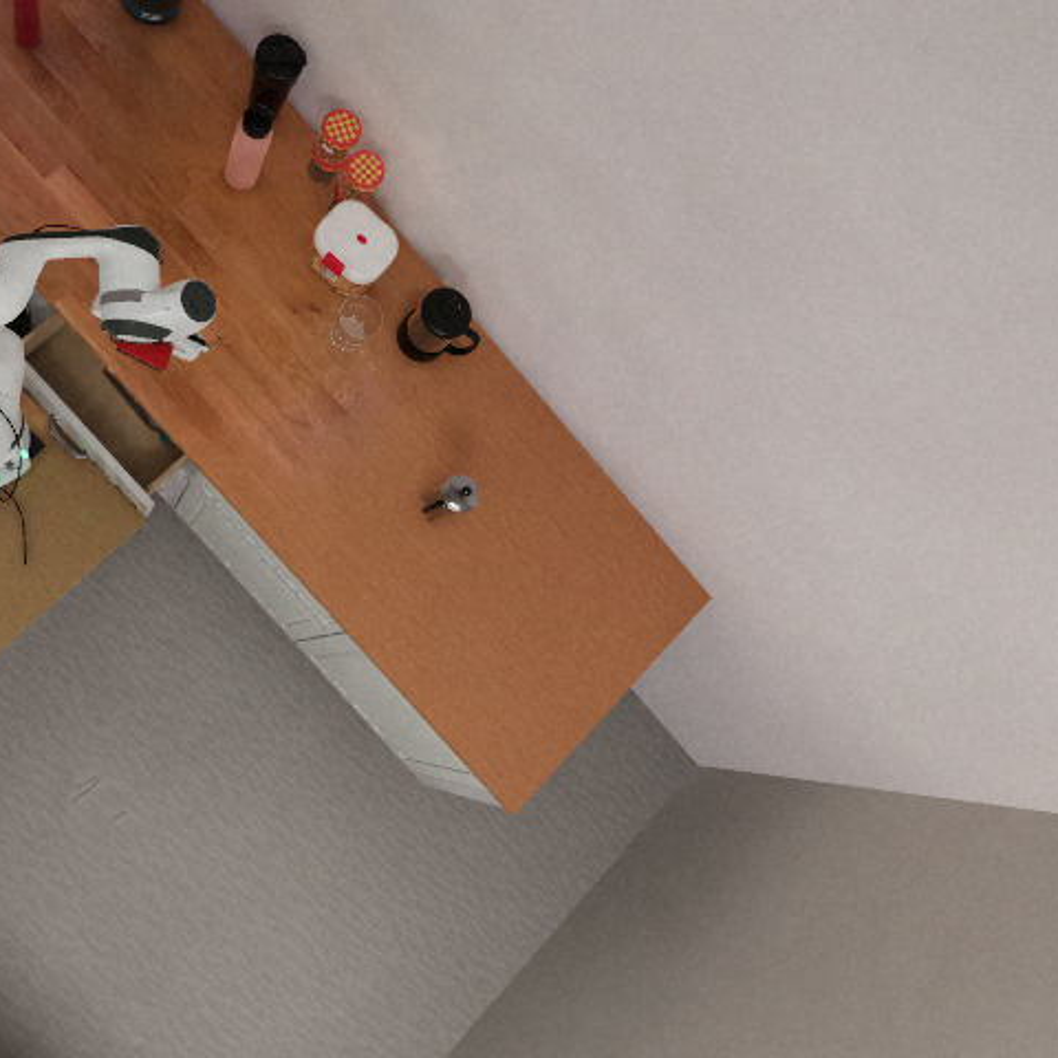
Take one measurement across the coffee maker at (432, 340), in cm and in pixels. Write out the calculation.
Actual size ≈ 15.1 cm
Edges: (398, 326), (466, 354)
Apparent size = √((466 - 398)² + (354 - 326)²) = 74 px
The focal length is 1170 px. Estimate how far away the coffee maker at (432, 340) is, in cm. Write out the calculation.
Distance = focal length · actual size / apparent size = 1170 · 15.1 / 74 = 238.7 cm
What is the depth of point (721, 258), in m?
1.757
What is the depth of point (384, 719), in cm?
275.9
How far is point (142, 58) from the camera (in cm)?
238.4
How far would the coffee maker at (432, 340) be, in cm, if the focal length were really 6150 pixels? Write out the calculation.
Distance = focal length · actual size / apparent size = 6150 · 15.1 / 74 = 1254.9 cm
